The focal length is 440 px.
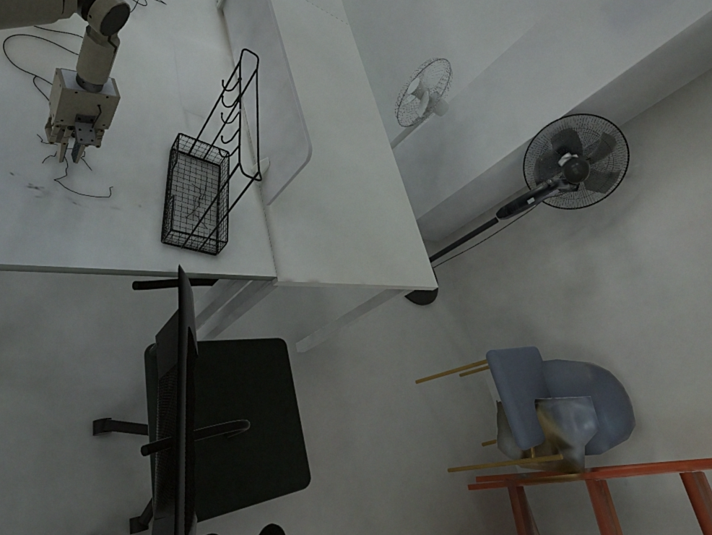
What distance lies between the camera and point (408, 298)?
2471 millimetres

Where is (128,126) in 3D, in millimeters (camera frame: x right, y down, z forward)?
(-489, -302, 935)

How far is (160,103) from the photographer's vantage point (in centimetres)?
101.8

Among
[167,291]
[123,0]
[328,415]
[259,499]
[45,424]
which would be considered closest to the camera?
[123,0]

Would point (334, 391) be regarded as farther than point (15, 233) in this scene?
Yes

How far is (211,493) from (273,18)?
116.7 centimetres

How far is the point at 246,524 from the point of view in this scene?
4.695ft

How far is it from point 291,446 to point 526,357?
1.28m

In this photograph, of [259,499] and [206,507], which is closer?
[206,507]

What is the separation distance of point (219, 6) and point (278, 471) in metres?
1.35

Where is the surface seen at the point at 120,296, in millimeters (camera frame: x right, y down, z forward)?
(-812, 102, 1498)

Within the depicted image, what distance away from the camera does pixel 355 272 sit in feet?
3.88

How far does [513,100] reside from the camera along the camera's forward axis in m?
2.15

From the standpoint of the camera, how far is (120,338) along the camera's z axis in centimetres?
143.9

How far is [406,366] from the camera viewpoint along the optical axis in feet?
7.31

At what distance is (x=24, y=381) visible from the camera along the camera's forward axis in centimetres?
123.1

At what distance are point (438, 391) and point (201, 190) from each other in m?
1.74
